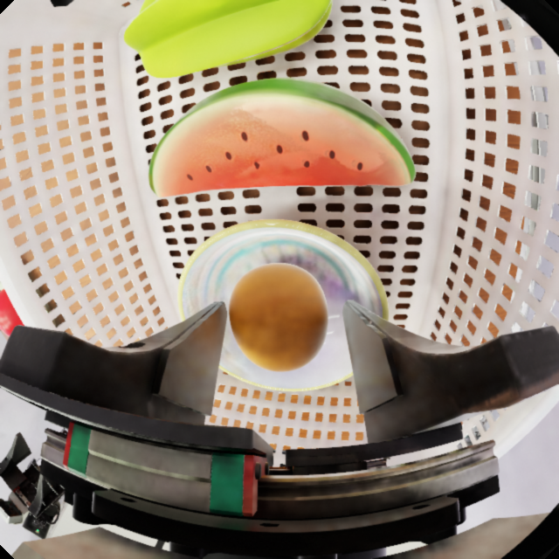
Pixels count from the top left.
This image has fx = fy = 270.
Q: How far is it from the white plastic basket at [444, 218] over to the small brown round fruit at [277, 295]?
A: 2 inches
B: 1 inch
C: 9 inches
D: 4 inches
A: D: 4 inches
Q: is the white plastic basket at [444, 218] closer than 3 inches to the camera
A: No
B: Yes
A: A: No
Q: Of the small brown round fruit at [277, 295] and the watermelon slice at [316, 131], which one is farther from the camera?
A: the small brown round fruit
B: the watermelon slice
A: A: the small brown round fruit
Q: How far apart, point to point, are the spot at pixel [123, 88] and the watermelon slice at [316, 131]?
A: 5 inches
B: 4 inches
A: A: 5 inches
